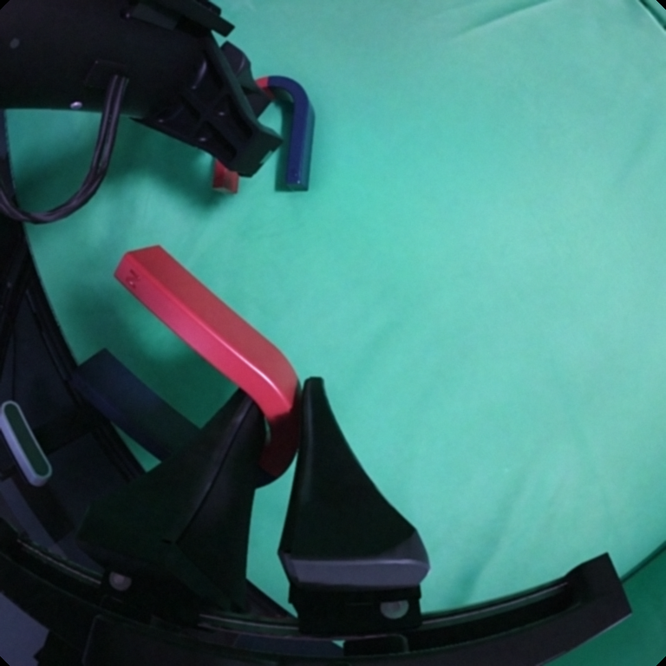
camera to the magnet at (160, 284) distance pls About 0.077 m
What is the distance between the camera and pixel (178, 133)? About 0.108 m
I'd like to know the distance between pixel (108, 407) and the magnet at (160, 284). About 0.052 m
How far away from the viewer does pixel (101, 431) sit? About 0.352 m
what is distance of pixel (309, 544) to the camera About 0.040 m
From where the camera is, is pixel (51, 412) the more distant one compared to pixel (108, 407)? Yes
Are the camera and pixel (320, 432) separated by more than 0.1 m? No
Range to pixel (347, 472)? About 0.062 m
